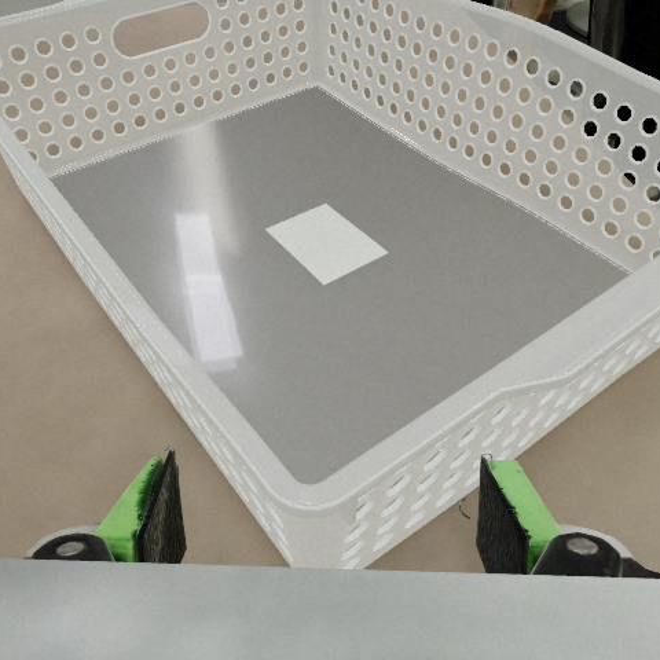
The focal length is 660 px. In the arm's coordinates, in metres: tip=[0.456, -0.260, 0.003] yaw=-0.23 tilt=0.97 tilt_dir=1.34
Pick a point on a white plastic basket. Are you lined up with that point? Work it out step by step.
White plastic basket: pixel (329, 311)
Spot straight below the gripper: (336, 576)
Gap right in the picture ≈ -0.005 m
Gap up in the picture ≈ 0.112 m
Picture right, in the arm's axes = (cos(yaw), sin(yaw)) = (cos(-0.23), sin(-0.23)) = (0.974, -0.228)
Picture up, in the arm's axes = (-sin(yaw), cos(yaw)) = (0.228, 0.974)
Move = gap right × picture right + gap up × picture up = -0.005 × (0.974, -0.228) + 0.112 × (0.228, 0.974) = (0.021, 0.110) m
Target = tip + move = (0.456, -0.260) + (0.021, 0.110) = (0.477, -0.150) m
Distance to move = √(0.021² + 0.110²) = 0.112 m
Lined up (within 0.02 m)? 0.112 ≥ 0.02, so no
